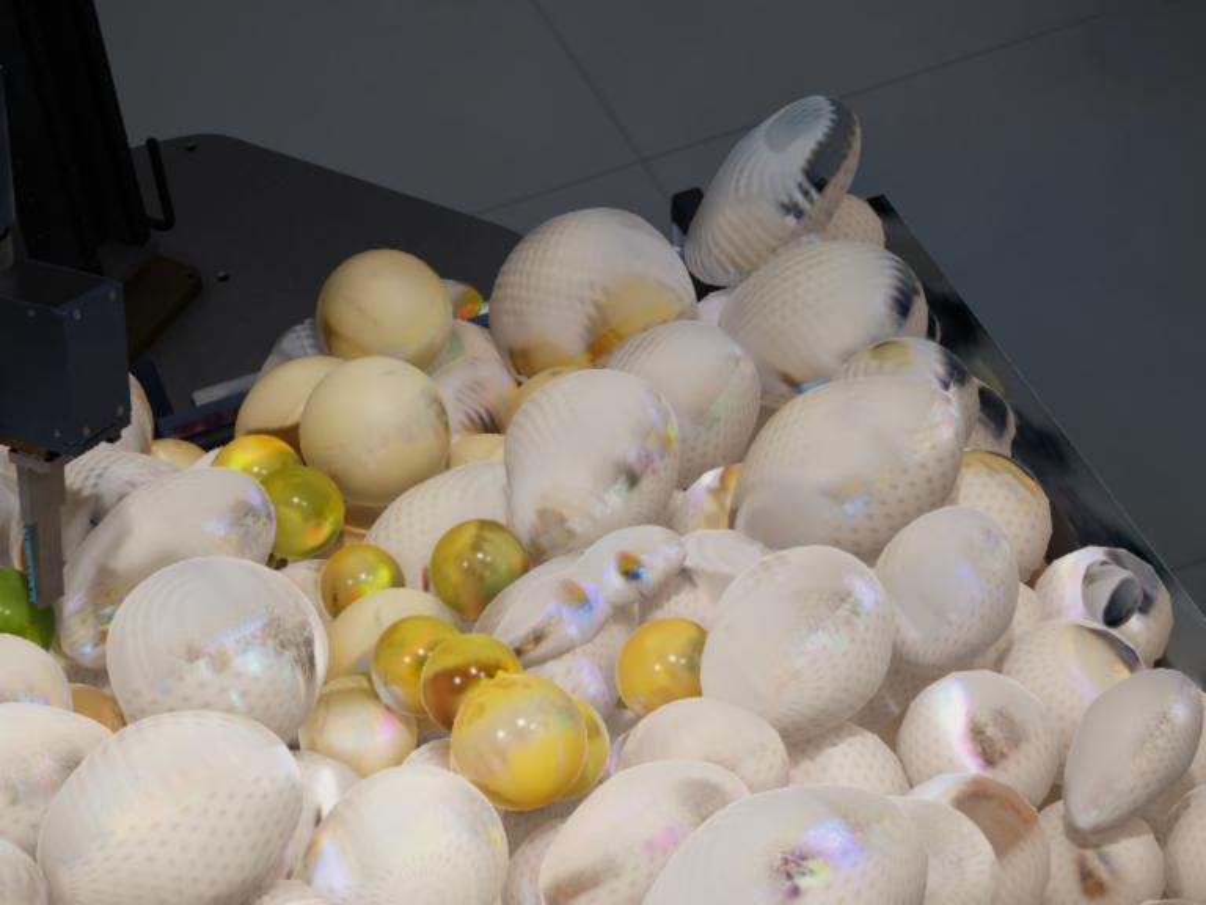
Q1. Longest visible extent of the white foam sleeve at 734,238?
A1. The longest measurement of the white foam sleeve at 734,238 is around 0.14 m.

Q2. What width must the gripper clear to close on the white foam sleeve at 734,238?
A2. In reality, the white foam sleeve at 734,238 is 0.07 m wide.

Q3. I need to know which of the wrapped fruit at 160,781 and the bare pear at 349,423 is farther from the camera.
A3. Comparing how far the wrapped fruit at 160,781 and the bare pear at 349,423 are from the camera, the farther is the bare pear.

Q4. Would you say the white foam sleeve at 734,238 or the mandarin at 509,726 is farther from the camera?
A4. In terms of distance to the camera, between the white foam sleeve at 734,238 and the mandarin at 509,726 the larger belongs to the white foam sleeve.

